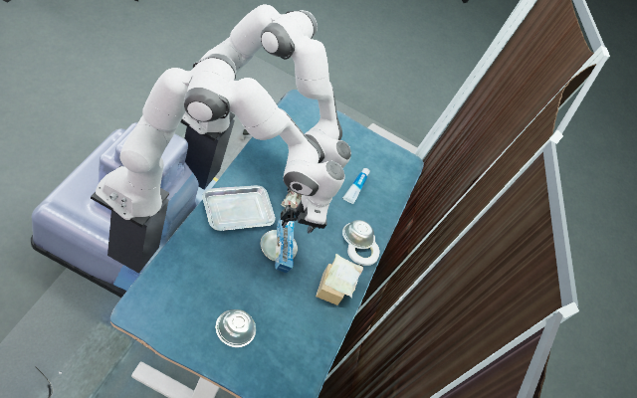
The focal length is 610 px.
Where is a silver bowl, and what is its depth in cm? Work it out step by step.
Pixel: (235, 330)
Opposite edges: (216, 328), (255, 328)
Apparent size = 255 - 216 = 39 px
Physical size ≈ 12.5 cm
Depth = focal length · physical size / apparent size = 610 · 12.5 / 39 = 195.5 cm
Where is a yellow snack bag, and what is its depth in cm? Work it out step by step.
Pixel: (346, 279)
Opposite edges: (329, 269), (357, 281)
Apparent size = √((357 - 329)² + (281 - 269)²) = 30 px
Physical size ≈ 10.6 cm
Depth = focal length · physical size / apparent size = 610 · 10.6 / 30 = 215.5 cm
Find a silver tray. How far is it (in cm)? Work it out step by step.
Pixel: (245, 208)
Opposite edges: (206, 210), (270, 204)
Apparent size = √((270 - 206)² + (210 - 204)²) = 64 px
Physical size ≈ 24.5 cm
Depth = focal length · physical size / apparent size = 610 · 24.5 / 64 = 233.5 cm
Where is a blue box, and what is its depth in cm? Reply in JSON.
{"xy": [285, 237], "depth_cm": 216.4}
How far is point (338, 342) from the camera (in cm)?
204.9
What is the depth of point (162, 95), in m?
1.663
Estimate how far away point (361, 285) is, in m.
2.217
